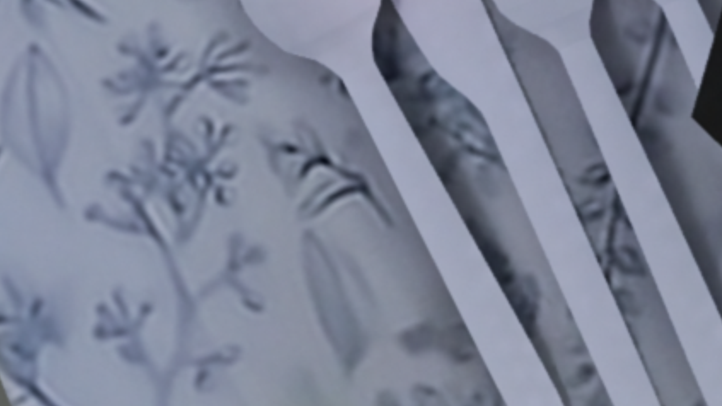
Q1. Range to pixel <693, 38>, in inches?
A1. 35.0 inches.

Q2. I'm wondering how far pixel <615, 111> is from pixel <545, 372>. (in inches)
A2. 2.5 inches.

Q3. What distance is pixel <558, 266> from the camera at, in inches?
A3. 35.0 inches.

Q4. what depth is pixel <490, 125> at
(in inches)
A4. 35.3 inches.

